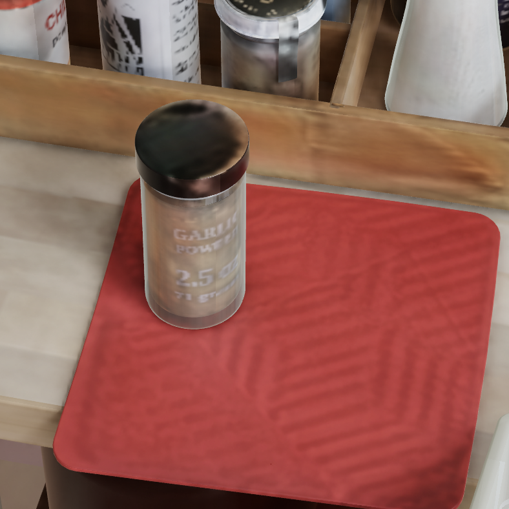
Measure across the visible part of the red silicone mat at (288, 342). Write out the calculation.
True size ≈ 18.7 cm
Edge pixels: (92, 317), (485, 368)
Apparent size = √((485 - 92)² + (368 - 317)²) = 396 px
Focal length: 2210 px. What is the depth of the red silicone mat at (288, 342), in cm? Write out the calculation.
Distance = focal length · true size / apparent size = 2210 · 18.7 / 396 = 104.4 cm
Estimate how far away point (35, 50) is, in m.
1.104
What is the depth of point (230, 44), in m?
1.078
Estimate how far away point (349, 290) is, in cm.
106.0
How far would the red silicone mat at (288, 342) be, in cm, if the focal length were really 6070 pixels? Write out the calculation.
Distance = focal length · true size / apparent size = 6070 · 18.7 / 396 = 286.6 cm
